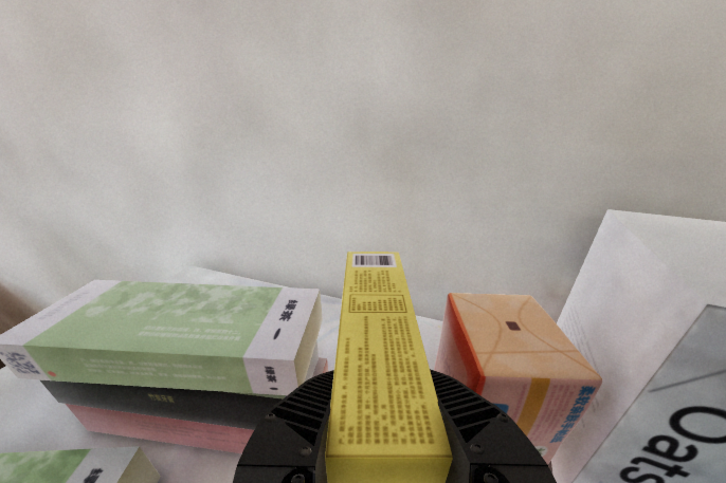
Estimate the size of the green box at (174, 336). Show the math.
Physical size ~ 19.2 cm
Edges: (8, 329), (315, 342)
Size in the image = sqrt((315 - 8)**2 + (342 - 329)**2) = 307 px
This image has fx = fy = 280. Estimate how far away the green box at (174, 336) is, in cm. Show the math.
Distance = focal length * physical size / size in the image = 280 * 19.2 / 307 = 17.5 cm
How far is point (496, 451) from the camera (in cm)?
8.2
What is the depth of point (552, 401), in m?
0.147
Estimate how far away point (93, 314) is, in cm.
18.7
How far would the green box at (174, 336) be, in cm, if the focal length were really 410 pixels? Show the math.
Distance = focal length * physical size / size in the image = 410 * 19.2 / 307 = 25.6 cm
